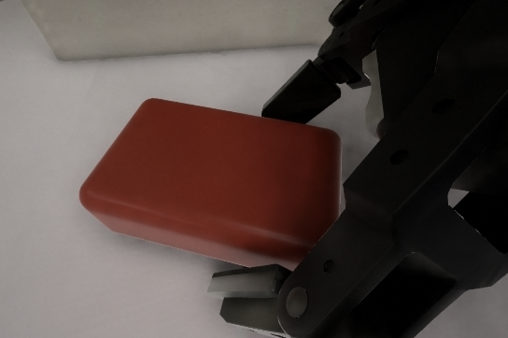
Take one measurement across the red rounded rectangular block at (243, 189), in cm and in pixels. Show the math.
Actual size ≈ 9.4 cm
Opposite edges: (97, 163), (339, 206)
Size in pixels = √((339 - 97)² + (206 - 163)²) = 246 px
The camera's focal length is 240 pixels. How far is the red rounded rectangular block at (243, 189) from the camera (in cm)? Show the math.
Distance = focal length · actual size / size in pixels = 240 · 9.4 / 246 = 9.2 cm
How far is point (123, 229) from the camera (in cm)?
10.0
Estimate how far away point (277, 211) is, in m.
0.08
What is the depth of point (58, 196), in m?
0.13
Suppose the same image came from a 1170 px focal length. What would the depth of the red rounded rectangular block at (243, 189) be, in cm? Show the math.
Distance = focal length · actual size / size in pixels = 1170 · 9.4 / 246 = 44.7 cm
